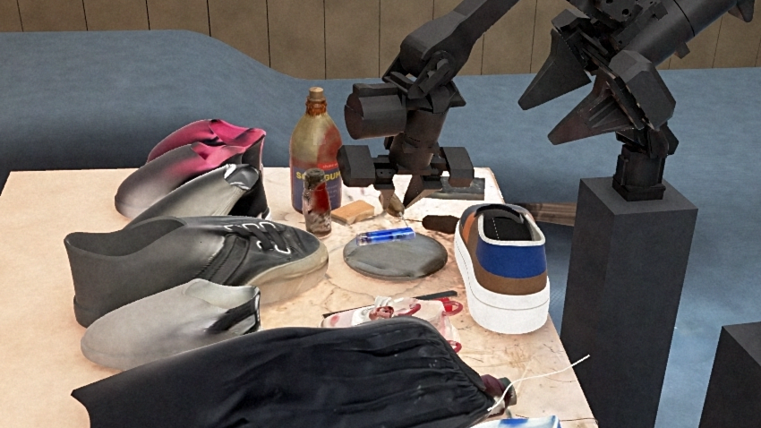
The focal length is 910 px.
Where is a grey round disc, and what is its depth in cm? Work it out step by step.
Pixel: (404, 257)
Edges: (345, 262), (447, 253)
Size in pixels = sqrt((447 - 345)**2 + (262 - 253)**2) = 102 px
Physical size ~ 13.5 cm
Distance from the camera = focal length * physical size / size in pixels = 910 * 13.5 / 102 = 120.4 cm
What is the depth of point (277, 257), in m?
1.08
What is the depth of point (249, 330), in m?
0.96
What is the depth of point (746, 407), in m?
1.07
